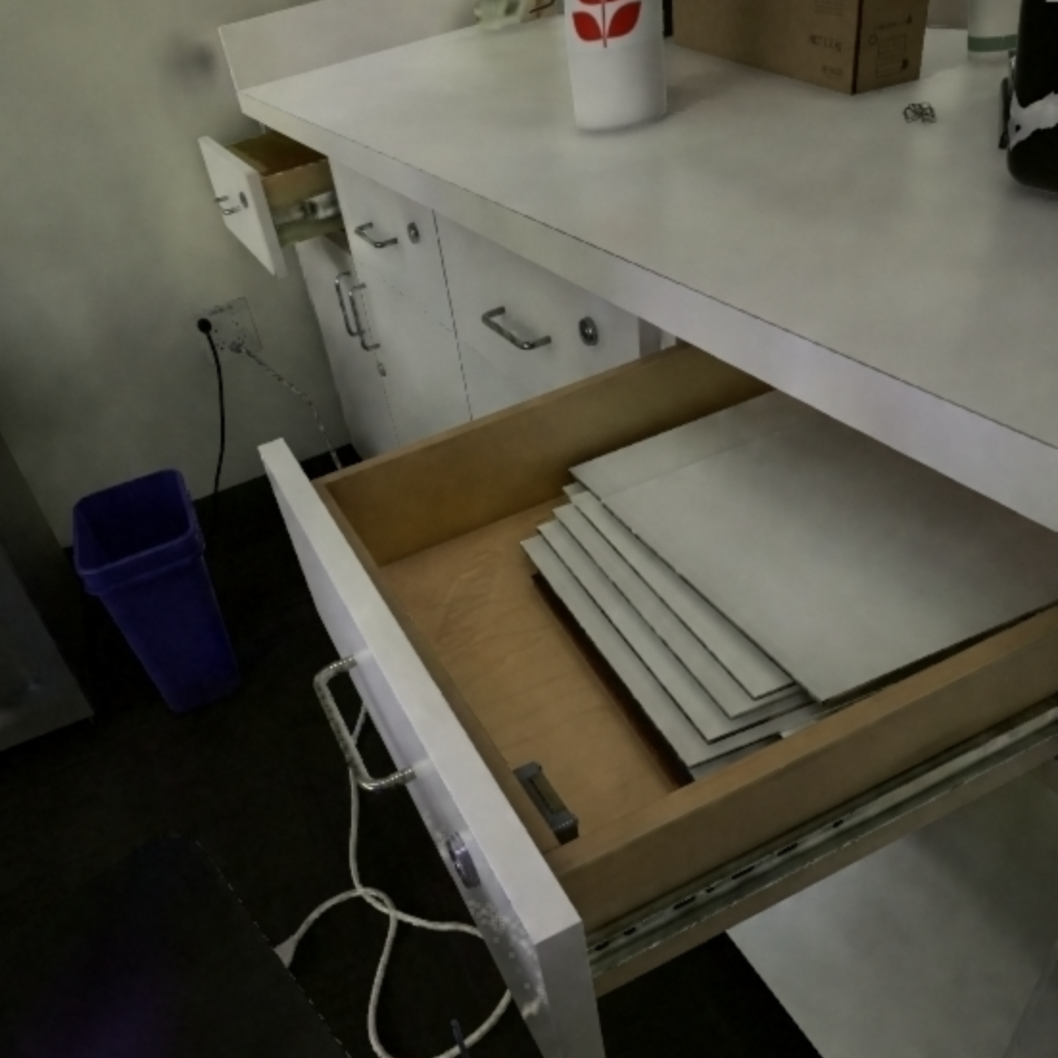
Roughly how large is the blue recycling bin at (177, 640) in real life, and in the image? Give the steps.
Physical size ≈ 42.2 cm
Edges: (117, 485), (191, 709)
Size in pixels = √((191 − 117)² + (709 − 485)²) = 236 px
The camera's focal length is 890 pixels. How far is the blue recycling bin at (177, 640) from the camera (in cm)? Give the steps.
Distance = focal length × physical size / size in pixels = 890 × 42.2 / 236 = 159.1 cm
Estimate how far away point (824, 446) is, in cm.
62.6
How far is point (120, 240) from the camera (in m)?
1.706
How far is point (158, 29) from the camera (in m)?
1.554
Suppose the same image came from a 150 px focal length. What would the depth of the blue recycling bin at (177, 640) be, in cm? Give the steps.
Distance = focal length × physical size / size in pixels = 150 × 42.2 / 236 = 26.8 cm
